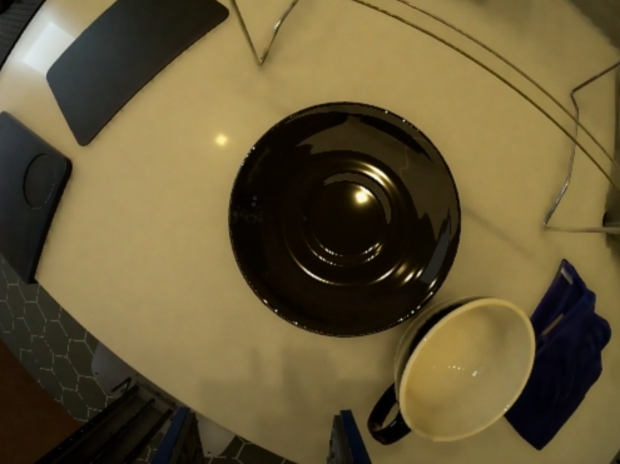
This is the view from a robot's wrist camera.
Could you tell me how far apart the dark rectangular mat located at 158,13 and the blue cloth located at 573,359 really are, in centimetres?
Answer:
roughly 55.3 centimetres
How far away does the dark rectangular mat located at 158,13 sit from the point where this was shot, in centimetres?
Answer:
The camera is 22.8 centimetres from the dark rectangular mat located at 158,13.
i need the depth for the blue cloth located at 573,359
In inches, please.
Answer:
Estimated at 8.3 inches.
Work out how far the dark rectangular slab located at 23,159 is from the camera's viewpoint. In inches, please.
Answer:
About 8.6 inches.
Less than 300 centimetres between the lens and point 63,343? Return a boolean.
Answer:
True
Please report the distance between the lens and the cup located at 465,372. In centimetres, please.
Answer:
21.1 centimetres or so.
